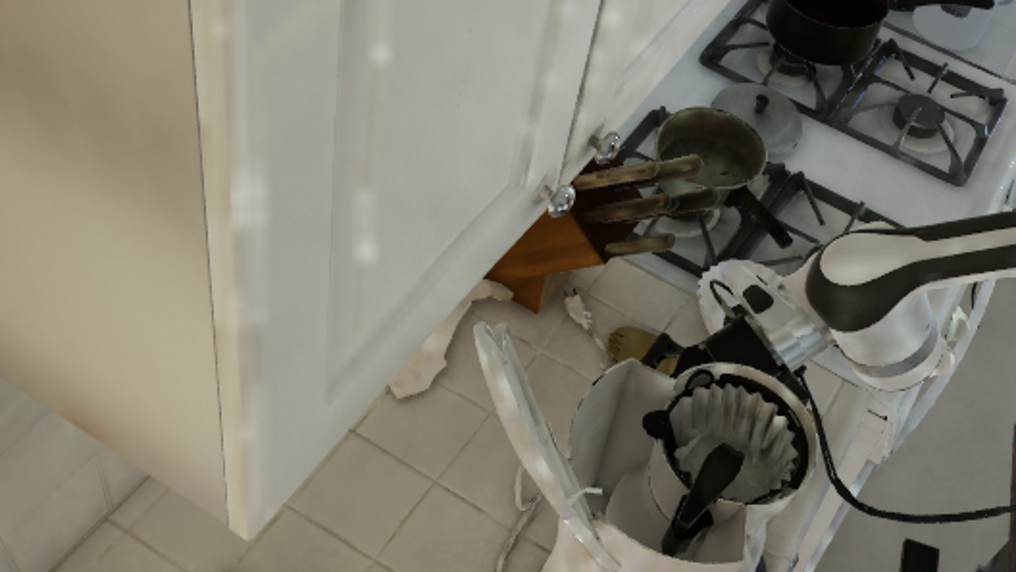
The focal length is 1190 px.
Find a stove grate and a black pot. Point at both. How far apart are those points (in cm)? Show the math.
Stove grate: at (849, 101), depth ≈ 188.5 cm
Black pot: at (818, 31), depth ≈ 185.1 cm
Offset across the image ≈ 11.7 cm
Depth offset = 188.5 - 185.1 = 3.4 cm
Total distance = sqrt(offset across the image^2 + depth offset^2) = sqrt(11.7^2 + 3.4^2) = 12.2 cm
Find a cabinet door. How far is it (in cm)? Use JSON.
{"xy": [358, 143], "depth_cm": 59.4}
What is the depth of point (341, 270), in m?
0.658
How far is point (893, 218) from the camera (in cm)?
173.1
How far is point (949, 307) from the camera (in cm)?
165.9
